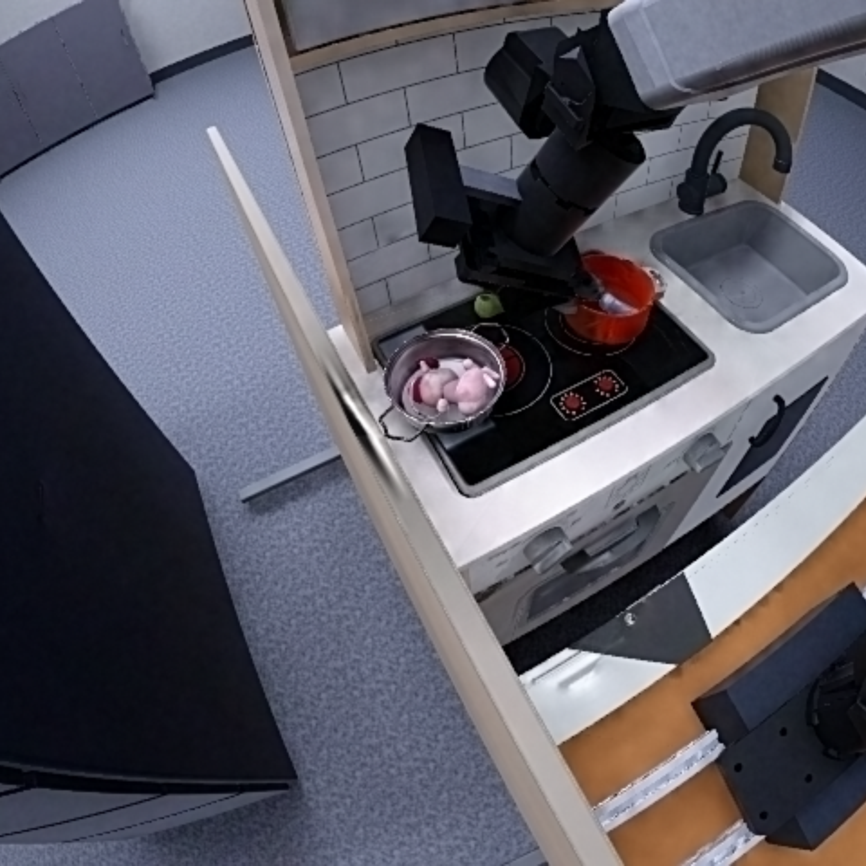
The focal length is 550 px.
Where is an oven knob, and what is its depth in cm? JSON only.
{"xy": [543, 543], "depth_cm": 42.0}
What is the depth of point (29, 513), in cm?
46.1
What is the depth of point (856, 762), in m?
0.233
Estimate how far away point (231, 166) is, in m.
0.512
